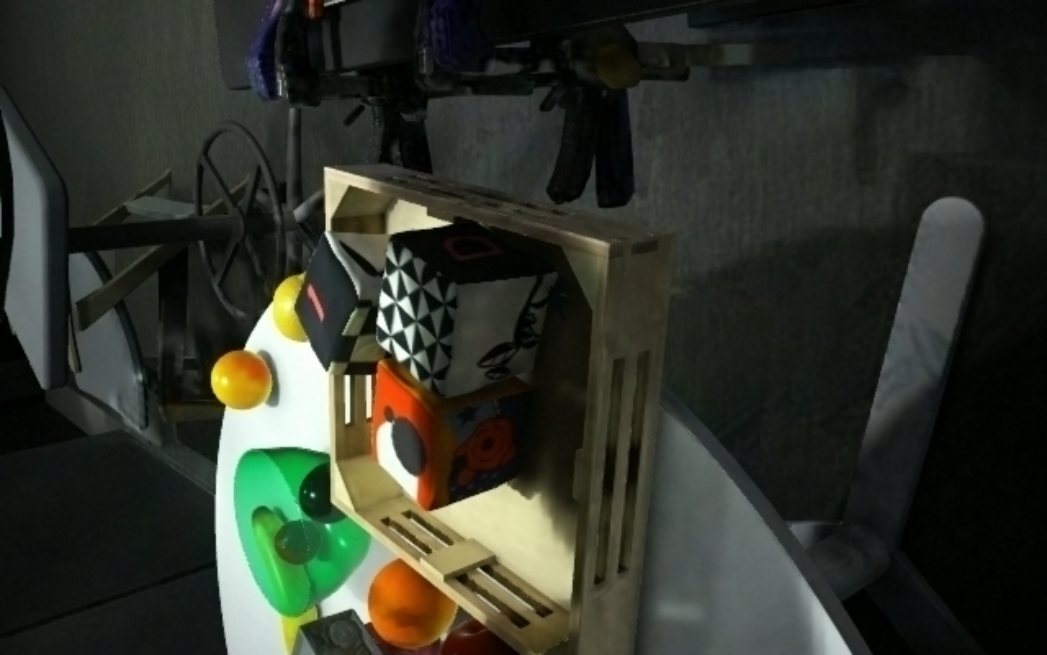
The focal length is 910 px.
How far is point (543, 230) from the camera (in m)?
0.508
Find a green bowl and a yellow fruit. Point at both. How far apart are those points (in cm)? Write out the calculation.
Green bowl: pixel (277, 533), depth ~ 87.8 cm
Yellow fruit: pixel (242, 390), depth ~ 91.8 cm
Difference across the image ~ 14.2 cm
Depth difference = 91.8 - 87.8 = 4.0 cm
Total distance = sqrt(difference across the image**2 + depth difference**2) = sqrt(14.2**2 + 4.0**2) = 14.8 cm
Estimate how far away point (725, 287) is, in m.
1.404
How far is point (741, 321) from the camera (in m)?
1.392
